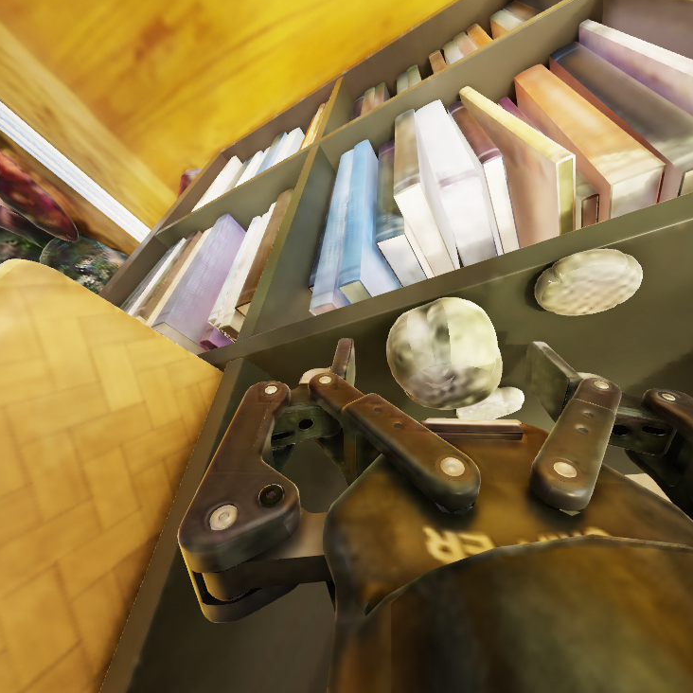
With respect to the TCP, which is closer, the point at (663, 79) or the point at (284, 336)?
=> That's the point at (284, 336).
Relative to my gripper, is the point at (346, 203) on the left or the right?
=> left
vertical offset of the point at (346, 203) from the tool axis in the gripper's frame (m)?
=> Jog 0.070 m up.
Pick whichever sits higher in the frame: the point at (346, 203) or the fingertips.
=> The point at (346, 203) is higher in the frame.
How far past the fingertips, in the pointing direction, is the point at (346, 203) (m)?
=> Roughly 0.221 m ahead of the tips.
